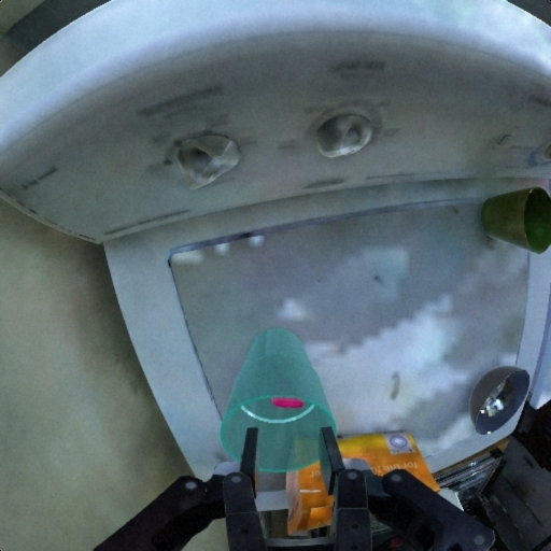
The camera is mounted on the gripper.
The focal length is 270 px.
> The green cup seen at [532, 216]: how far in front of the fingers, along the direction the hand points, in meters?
0.105 meters
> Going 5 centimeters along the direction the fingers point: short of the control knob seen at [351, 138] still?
Nope
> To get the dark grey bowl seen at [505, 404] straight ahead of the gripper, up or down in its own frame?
Down
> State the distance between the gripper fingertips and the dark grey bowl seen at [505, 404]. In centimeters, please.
43.7 centimeters
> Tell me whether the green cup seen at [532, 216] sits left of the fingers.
Nope
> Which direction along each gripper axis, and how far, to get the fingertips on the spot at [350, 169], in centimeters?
5.5 centimeters to the right, 17.6 centimeters up, 9.2 centimeters forward
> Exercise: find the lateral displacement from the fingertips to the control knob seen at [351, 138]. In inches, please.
1.6 inches to the right
